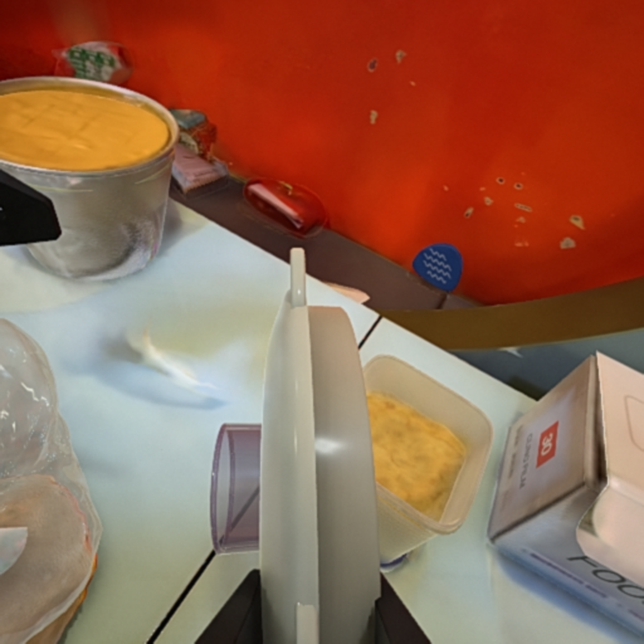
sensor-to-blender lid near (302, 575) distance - 0.077 m.
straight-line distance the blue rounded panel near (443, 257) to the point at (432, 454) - 1.117 m.
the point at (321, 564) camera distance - 0.084 m.
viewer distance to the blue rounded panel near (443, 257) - 1.350 m.
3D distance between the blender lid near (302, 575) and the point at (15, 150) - 0.458 m.
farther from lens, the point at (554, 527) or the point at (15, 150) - The point at (15, 150).
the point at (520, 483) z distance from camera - 0.363 m.
